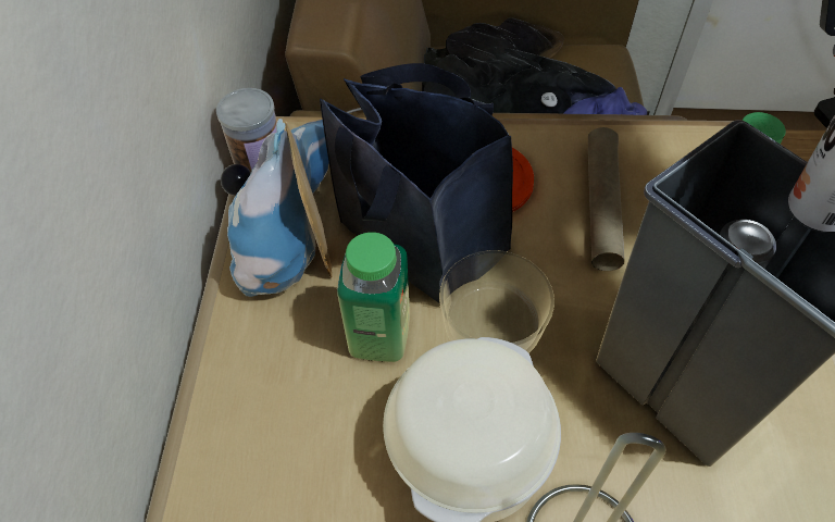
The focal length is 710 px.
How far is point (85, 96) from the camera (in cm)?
71.6
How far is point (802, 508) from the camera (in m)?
0.84
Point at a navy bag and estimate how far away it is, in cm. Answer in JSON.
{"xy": [432, 160], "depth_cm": 100.3}
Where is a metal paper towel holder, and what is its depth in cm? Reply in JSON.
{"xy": [614, 451], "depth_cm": 60.0}
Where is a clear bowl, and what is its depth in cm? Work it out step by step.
Position in the image: (521, 310)
Endpoints: (440, 290), (553, 307)
Span in the image = sqrt((553 - 440)**2 + (307 - 290)**2) = 114 px
True span ~ 14.9 cm
Depth = focal length * true span / span in the image = 710 * 14.9 / 114 = 92.8 cm
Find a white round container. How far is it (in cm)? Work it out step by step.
Position in the image: (441, 427)
Endpoints: (411, 366), (534, 489)
Span in the image = sqrt((534 - 411)**2 + (489 - 366)**2) = 174 px
True span ~ 18.9 cm
Depth = focal length * true span / span in the image = 710 * 18.9 / 174 = 77.1 cm
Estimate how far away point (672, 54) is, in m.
2.02
